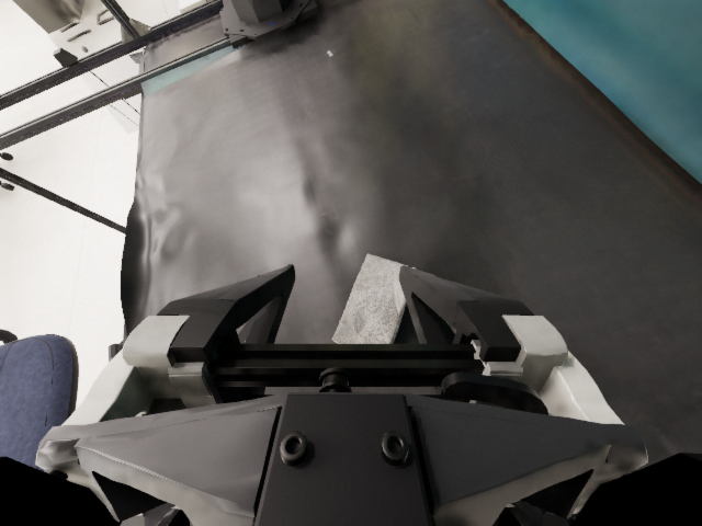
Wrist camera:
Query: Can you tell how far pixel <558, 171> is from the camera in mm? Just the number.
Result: 311
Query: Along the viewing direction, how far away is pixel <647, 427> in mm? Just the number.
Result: 215
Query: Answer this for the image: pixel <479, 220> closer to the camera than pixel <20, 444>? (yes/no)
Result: yes
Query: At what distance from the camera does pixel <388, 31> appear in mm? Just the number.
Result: 467
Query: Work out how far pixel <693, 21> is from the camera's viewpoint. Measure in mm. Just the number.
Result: 246
